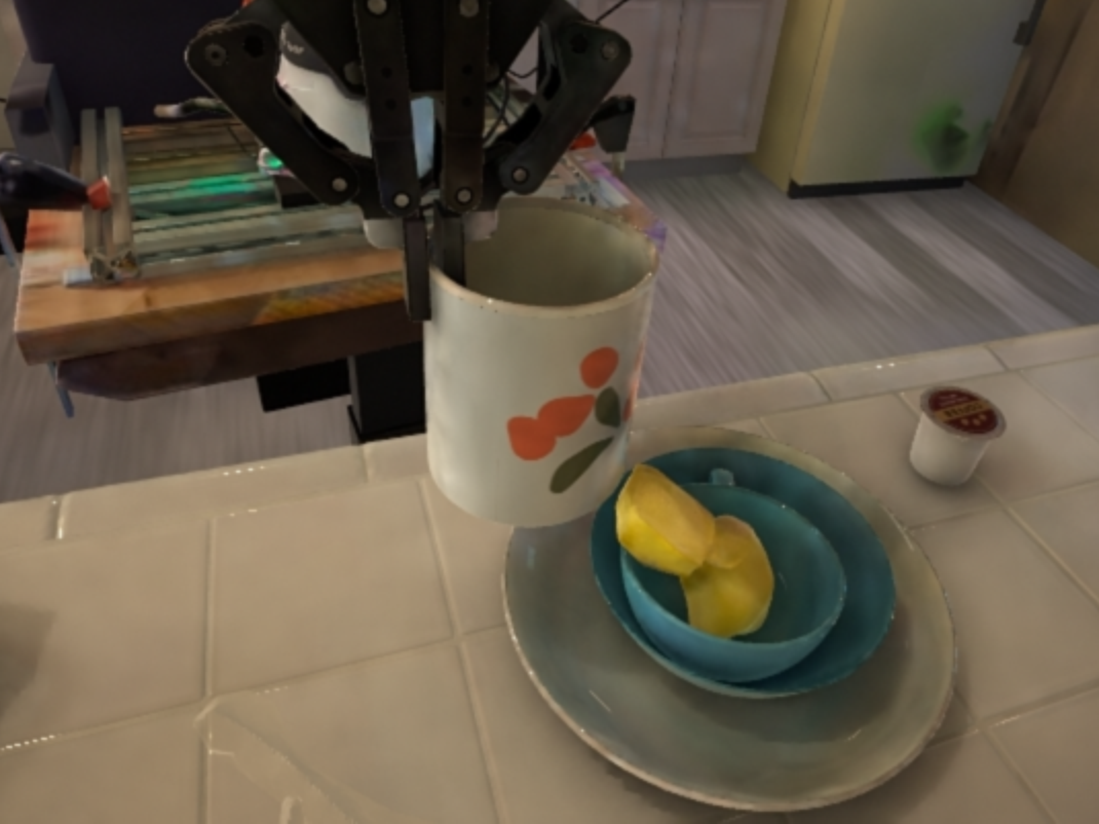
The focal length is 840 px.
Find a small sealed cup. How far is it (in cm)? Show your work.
Position in the image: (966, 424)
Edges: (918, 470), (977, 394)
Apparent size = √((977 - 918)² + (470 - 394)²) = 96 px
Actual size ≈ 6.0 cm
Distance from the camera = focal length · actual size / apparent size = 840 · 6.0 / 96 = 52.5 cm
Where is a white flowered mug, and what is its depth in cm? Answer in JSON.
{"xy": [535, 444], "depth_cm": 29.2}
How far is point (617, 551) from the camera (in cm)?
42.2
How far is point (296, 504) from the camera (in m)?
0.464
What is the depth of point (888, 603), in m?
0.386
